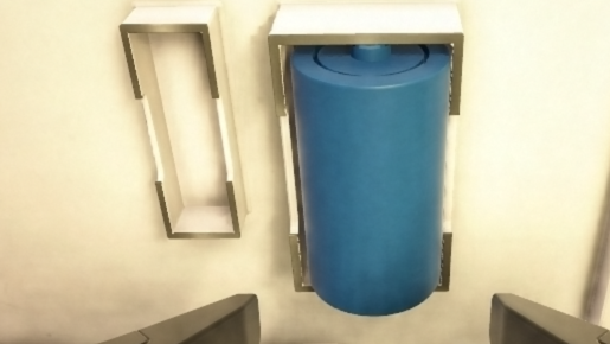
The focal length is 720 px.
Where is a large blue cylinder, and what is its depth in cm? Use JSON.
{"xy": [395, 265], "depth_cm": 16.0}
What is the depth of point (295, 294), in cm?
20.8
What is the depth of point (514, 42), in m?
0.163
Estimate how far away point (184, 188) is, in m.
0.186
